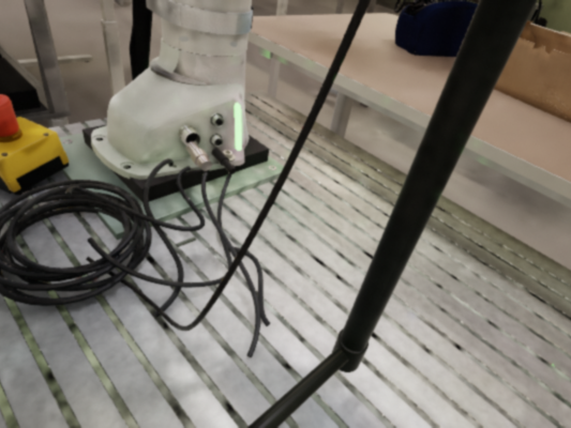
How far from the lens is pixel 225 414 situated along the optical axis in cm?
30.9

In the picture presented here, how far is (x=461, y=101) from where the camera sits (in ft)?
0.584

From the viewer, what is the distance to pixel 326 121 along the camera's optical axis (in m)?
2.549

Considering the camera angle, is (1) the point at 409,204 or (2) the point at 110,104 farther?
(2) the point at 110,104

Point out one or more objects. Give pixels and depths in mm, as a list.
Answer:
- black cables (70, 192): 380 mm
- emergency stop button (26, 154): 463 mm

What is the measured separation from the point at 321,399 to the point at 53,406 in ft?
0.694

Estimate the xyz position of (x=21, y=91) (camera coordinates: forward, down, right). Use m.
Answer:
(1.766, -0.550, -1.176)

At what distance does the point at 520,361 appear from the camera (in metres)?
0.384

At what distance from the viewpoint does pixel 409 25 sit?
2.409 ft

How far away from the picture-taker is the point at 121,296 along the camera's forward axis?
1.260 ft

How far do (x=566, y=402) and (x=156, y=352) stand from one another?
1.288ft

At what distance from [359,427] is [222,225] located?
0.278 m

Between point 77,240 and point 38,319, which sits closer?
point 38,319

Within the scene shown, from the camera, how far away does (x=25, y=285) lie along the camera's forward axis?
34.3 cm

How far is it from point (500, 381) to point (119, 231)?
0.434 m

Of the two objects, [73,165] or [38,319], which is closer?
[38,319]

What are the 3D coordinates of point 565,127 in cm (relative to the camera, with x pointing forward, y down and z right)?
(54.5, -12.9, 42.0)

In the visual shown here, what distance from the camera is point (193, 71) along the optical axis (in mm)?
484
